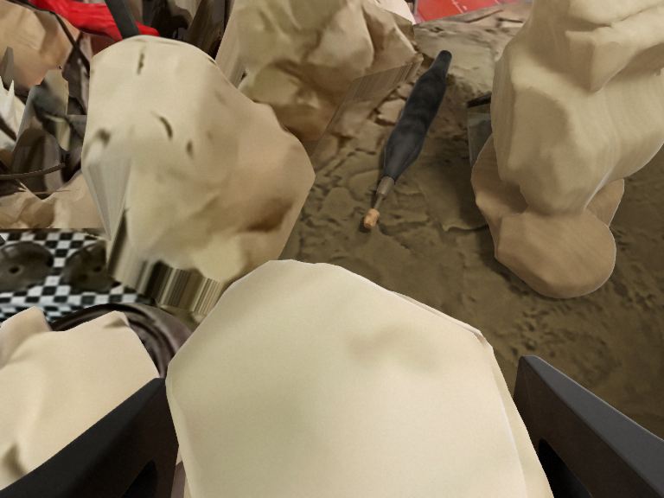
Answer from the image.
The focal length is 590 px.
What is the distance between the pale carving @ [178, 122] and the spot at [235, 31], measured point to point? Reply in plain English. The distance is about 11.4 centimetres.
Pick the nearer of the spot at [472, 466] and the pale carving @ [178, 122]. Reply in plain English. The spot at [472, 466] is closest.
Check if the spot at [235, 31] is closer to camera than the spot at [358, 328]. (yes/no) no
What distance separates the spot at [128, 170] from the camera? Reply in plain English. Roughly 28.0 centimetres from the viewpoint.
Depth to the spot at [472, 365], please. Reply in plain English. Somewhere near 8.0 centimetres.
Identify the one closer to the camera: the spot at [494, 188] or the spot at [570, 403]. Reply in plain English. The spot at [570, 403] is in front.
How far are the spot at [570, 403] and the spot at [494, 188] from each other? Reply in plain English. That's roughly 25.2 centimetres.
